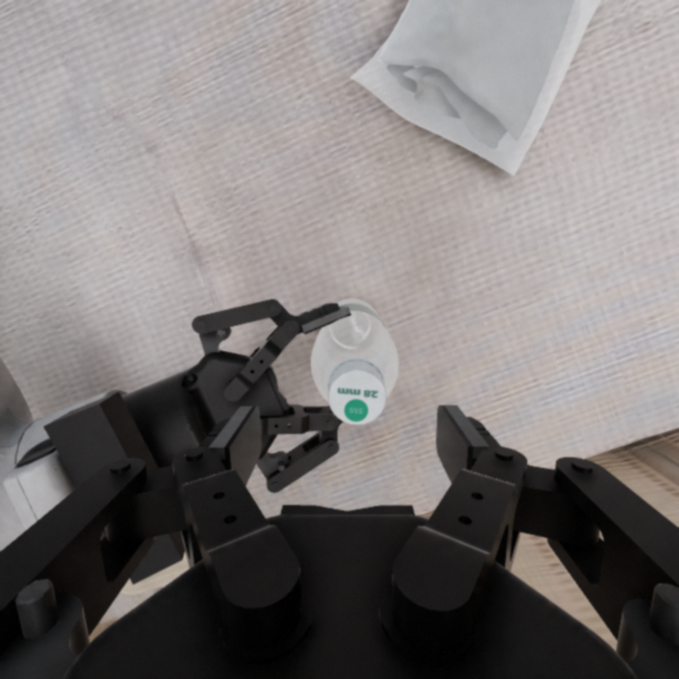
Input: Which is the closer of the two, the spot at pixel <91, 568> or the spot at pixel <187, 414>?
Output: The spot at pixel <91, 568>
Input: So how far is the spot at pixel <91, 568> from the spot at pixel <610, 657>? (in inches)
Output: ~3.8 inches
Input: Find the distance between the spot at pixel <369, 457> and the camera. (in inches)
Output: ~17.0 inches
Input: Compute the depth of the spot at pixel <138, 393> in camera coordinates. (in inches)
Output: ~9.3 inches
Input: What's the distance to the spot at pixel <15, 492> from the camera position? (in inches)
Output: ~6.2 inches
